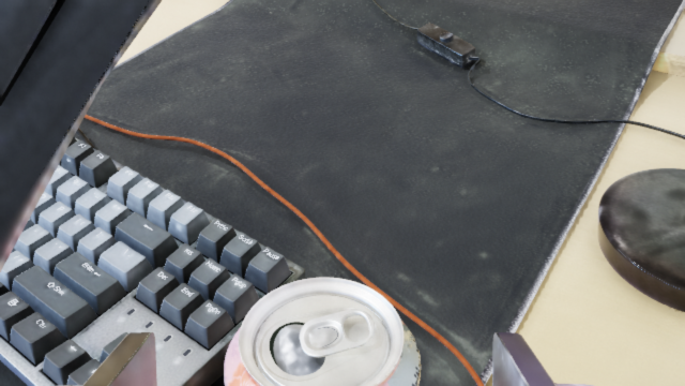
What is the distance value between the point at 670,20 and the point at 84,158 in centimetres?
52.5

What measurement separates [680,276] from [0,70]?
16.82 inches

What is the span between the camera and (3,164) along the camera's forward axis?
0.03m

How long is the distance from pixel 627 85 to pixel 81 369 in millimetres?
472

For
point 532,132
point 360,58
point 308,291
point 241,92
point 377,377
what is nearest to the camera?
point 377,377

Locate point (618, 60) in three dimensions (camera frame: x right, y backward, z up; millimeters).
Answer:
(235, -610, 113)

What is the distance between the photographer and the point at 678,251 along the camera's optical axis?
416 mm

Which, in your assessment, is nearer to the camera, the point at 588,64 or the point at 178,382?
the point at 178,382

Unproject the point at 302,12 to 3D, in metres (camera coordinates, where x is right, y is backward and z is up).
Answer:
(-0.040, -0.705, 0.178)

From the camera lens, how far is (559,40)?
634mm

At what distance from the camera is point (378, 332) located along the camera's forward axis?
23.7cm

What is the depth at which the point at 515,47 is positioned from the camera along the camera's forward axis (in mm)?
636

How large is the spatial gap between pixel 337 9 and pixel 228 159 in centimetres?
26.8

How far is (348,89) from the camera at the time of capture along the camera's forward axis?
0.59 metres

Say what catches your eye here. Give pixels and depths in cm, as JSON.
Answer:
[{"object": "red mouse cable", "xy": [478, 380], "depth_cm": 35.9}]

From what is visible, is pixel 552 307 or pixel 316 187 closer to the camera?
pixel 552 307

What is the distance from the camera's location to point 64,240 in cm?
40.8

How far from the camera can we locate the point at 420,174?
0.50 metres
